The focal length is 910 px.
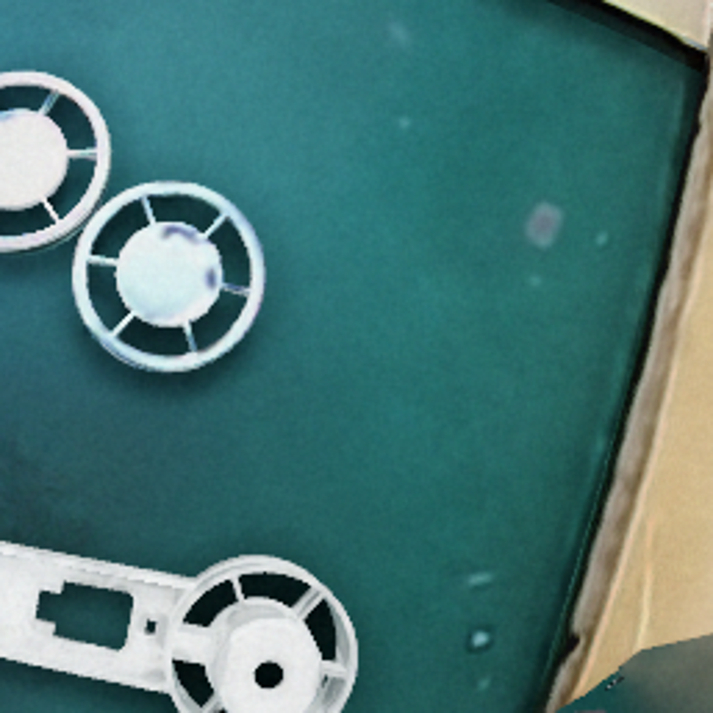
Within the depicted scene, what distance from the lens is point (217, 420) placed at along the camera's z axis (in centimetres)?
18.7

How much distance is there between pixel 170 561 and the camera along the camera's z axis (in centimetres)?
18.2

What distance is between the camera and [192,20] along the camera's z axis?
7.61 inches

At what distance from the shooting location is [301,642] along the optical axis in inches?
6.30

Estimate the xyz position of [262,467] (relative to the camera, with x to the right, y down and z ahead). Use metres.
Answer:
(-0.020, 0.023, 0.189)

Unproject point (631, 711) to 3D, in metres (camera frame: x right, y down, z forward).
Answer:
(0.031, 0.038, 0.091)

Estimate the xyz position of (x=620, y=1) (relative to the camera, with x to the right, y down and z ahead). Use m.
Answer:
(0.064, -0.088, 0.206)

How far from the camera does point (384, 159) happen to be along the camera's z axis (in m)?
0.201

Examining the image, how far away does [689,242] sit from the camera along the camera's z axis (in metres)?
0.197

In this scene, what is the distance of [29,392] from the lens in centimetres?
17.8

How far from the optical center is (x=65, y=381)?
0.180 m

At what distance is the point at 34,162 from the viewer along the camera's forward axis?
17.5 cm
